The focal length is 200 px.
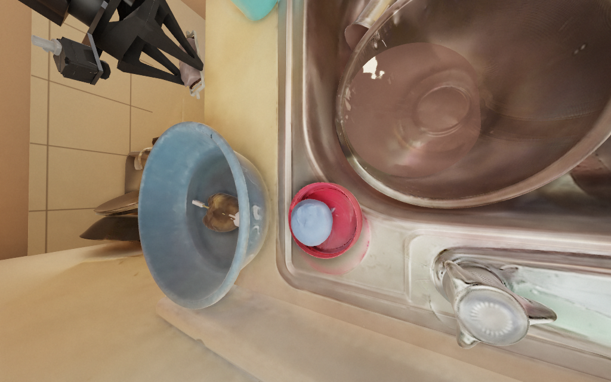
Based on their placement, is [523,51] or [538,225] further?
[523,51]

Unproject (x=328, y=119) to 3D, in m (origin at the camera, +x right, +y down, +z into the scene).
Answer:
(0.037, -0.115, 0.319)

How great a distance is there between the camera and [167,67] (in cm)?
29.4

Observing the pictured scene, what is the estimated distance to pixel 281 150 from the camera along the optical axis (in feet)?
0.899

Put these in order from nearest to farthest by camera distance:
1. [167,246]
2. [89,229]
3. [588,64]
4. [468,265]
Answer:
[468,265] < [588,64] < [167,246] < [89,229]

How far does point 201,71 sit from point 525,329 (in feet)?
1.374

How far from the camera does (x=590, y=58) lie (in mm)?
192

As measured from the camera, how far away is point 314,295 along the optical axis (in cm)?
25.0

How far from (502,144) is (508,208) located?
3.22 inches

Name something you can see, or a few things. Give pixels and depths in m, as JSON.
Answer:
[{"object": "blue basin", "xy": [187, 174], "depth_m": 0.343}, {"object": "blue soap ball", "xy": [308, 230], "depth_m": 0.225}, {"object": "plate", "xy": [115, 205], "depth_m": 0.676}, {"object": "clear tap knob", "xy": [481, 291], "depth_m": 0.123}]

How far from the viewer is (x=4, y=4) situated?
1.800ft

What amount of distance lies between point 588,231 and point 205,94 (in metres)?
0.500

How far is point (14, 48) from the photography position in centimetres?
56.2

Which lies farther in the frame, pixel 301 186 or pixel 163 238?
pixel 163 238

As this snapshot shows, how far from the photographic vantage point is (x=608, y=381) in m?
0.138

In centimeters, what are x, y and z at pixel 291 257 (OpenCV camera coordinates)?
(-1.9, 9.1, 27.0)

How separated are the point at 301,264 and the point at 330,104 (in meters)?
0.252

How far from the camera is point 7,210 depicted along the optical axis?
55.3 centimetres
